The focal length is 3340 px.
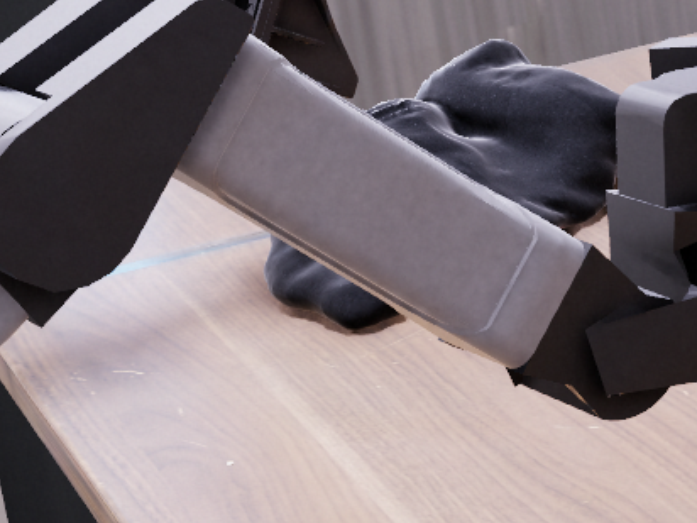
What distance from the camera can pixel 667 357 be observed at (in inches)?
51.38

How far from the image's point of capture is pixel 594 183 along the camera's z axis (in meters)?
1.912

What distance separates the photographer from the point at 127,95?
1168 millimetres

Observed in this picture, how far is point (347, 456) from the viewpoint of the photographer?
1.606 meters

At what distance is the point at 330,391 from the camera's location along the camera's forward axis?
5.575ft

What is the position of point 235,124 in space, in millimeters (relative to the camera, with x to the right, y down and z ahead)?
(-41, -50, 1206)

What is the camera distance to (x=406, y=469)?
1575 mm

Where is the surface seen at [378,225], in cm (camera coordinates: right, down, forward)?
(1.1, -1.3, 125.1)

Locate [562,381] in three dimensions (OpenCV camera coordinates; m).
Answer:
(0.083, 0.046, 1.294)

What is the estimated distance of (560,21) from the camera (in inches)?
137.80

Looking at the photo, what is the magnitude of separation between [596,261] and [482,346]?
56 mm

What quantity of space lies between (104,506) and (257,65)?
45.6 centimetres

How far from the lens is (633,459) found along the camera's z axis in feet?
5.047

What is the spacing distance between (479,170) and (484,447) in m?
0.315

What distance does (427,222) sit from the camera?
126.0cm

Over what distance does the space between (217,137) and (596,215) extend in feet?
2.405
